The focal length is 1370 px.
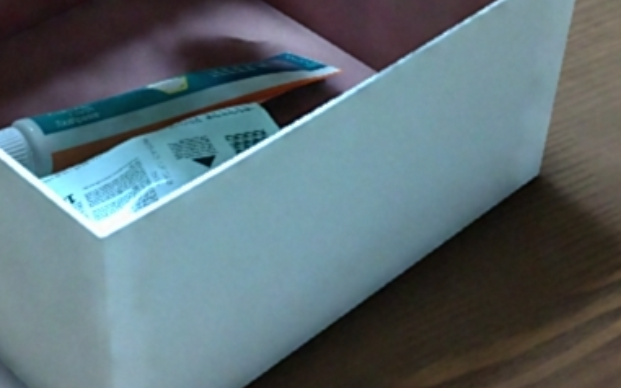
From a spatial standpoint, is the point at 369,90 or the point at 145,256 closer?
the point at 145,256

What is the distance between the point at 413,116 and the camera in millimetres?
395

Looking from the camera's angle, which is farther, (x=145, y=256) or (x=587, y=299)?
(x=587, y=299)

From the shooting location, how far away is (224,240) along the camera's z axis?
0.36m

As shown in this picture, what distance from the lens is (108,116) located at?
451 millimetres

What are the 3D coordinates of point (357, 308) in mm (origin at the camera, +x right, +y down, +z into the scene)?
(15, 36, 433)

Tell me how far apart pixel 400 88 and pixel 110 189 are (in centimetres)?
9.3

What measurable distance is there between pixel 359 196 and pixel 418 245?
0.05 metres

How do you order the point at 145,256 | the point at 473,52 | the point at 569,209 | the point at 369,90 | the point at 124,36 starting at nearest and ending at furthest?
the point at 145,256
the point at 369,90
the point at 473,52
the point at 569,209
the point at 124,36

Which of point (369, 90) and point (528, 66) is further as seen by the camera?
point (528, 66)

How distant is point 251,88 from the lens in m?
0.48

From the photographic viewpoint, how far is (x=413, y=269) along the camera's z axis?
447 millimetres

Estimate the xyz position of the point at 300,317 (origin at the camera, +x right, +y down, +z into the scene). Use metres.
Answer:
(-0.003, 0.037, 0.409)

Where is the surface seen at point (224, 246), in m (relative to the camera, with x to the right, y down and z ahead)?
(-0.023, 0.014, 0.358)

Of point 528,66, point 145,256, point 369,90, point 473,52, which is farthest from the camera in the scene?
point 528,66

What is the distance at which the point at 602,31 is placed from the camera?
1.809 ft

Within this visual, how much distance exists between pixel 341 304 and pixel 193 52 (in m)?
0.14

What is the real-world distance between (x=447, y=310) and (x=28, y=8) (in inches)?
8.14

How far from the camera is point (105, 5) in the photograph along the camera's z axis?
544mm

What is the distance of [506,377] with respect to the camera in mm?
416

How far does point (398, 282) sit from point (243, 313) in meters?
0.07

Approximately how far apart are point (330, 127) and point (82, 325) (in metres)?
0.08

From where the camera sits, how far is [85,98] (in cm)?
50.0
